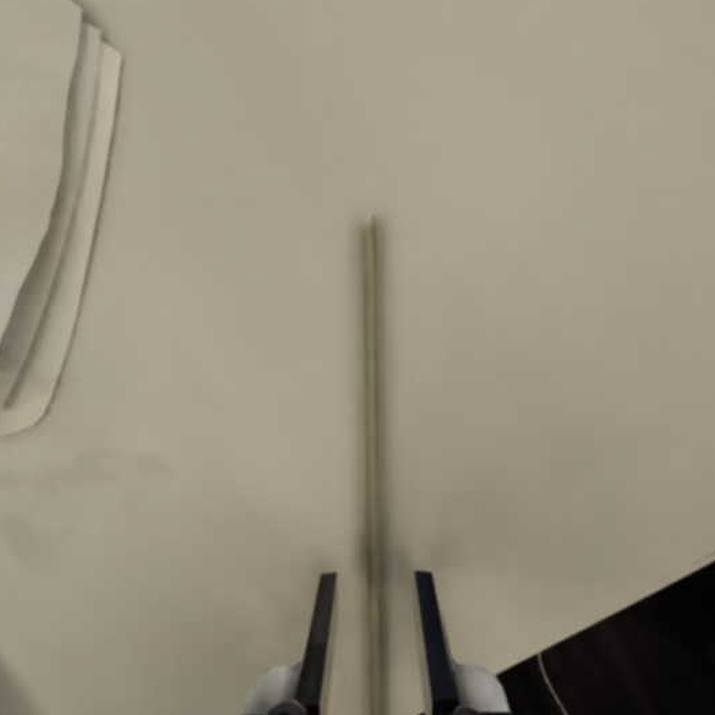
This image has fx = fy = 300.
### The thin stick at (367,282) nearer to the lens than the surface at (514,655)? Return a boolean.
True

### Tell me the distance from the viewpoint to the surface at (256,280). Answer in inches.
4.4 inches.

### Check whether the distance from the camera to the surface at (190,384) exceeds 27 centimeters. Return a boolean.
False

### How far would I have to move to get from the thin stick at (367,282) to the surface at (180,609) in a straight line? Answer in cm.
15.8 centimeters.

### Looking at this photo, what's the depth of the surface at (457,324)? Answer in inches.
4.4 inches.

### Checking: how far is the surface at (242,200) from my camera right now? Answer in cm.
10.7 centimeters.

